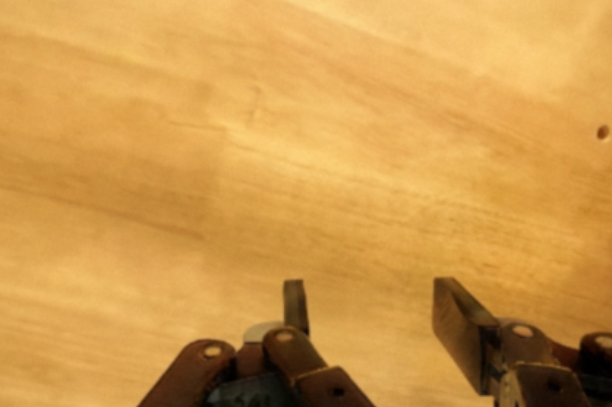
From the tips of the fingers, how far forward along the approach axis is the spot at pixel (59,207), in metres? 0.110 metres or so.
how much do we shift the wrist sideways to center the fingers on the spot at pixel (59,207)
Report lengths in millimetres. 163 millimetres left, roughly.
